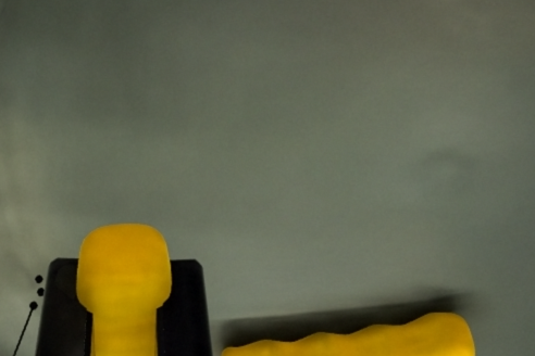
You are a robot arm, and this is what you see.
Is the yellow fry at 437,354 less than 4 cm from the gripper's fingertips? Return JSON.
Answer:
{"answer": false}
